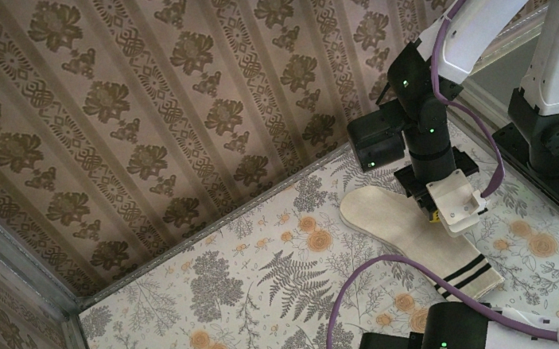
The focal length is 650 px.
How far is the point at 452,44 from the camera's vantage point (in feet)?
2.391

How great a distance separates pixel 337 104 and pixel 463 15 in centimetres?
43.6

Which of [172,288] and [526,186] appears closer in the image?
[526,186]

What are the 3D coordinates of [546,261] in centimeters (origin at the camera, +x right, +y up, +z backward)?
(37.2, -12.1, -89.6)

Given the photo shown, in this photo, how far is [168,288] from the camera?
3.460 ft

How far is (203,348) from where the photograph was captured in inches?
37.98

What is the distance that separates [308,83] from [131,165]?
319 millimetres

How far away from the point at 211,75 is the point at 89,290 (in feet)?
1.475

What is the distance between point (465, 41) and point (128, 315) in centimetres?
66.7

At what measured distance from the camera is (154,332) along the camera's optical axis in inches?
39.66

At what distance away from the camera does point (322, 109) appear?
1132 millimetres

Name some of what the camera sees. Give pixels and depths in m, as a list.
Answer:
- white sock (344, 222): 1.032 m

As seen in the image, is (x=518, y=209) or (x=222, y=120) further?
(x=222, y=120)

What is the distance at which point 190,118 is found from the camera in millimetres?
1015

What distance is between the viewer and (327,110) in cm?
113.8

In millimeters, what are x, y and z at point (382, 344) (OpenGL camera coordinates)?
(100, -166, -629)

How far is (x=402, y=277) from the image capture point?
3.100 ft

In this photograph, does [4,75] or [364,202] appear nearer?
[4,75]
